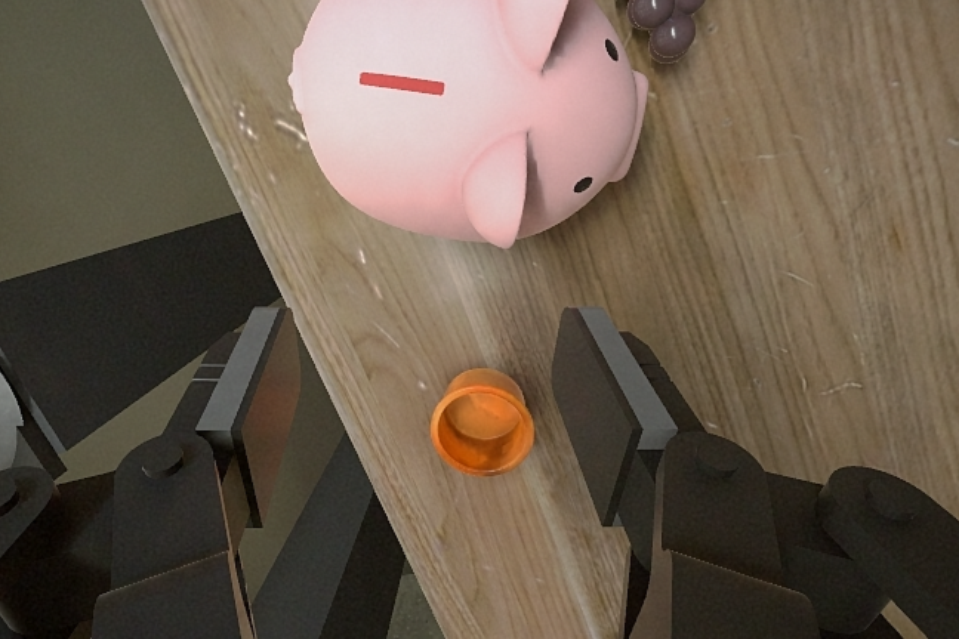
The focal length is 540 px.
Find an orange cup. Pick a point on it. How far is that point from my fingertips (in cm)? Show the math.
Where the fingertips would meet: at (427, 351), depth ≈ 11.2 cm
Orange cup: at (493, 414), depth ≈ 34.6 cm
Ahead = object depth - fingertip depth = 34.6 - 11.2 = 23.4 cm
Right of the fingertips ≈ 5.2 cm
Down from the fingertips ≈ 5.5 cm
Total distance = √(ahead² + right² + down²) = √(23.4² + 5.2² + 5.5²) = 24.6 cm
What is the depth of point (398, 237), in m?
0.32
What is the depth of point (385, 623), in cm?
80.1
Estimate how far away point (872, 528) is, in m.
0.06
